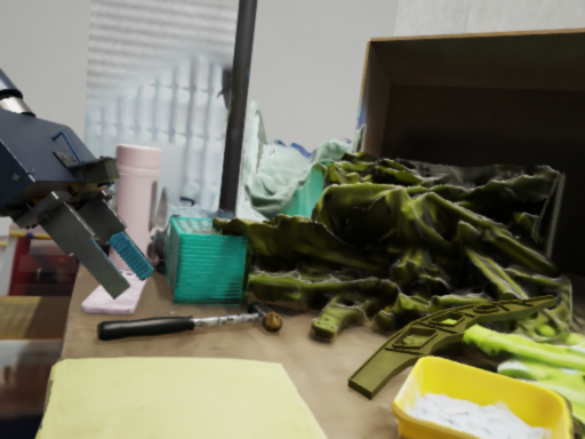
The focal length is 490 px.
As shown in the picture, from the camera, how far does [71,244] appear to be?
387 mm

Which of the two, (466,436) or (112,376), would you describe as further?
(112,376)

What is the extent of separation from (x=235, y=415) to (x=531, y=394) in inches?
9.66

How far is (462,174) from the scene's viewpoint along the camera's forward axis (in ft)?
2.806

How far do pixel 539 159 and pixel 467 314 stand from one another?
0.810m

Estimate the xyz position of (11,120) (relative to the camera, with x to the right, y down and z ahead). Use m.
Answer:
(-0.221, -0.078, 0.385)

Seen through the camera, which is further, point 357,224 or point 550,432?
point 357,224

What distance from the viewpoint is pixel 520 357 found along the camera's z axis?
51.1 cm

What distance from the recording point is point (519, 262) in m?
0.729

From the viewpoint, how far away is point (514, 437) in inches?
15.09

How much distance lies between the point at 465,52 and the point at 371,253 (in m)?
0.437

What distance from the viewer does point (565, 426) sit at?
351mm

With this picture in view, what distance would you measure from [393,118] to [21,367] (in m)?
1.142

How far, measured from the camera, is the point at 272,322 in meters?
0.572

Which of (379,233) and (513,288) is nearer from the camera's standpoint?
(513,288)

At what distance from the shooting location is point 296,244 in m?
0.698

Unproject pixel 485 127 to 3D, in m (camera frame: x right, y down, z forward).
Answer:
(0.502, -0.240, 1.274)
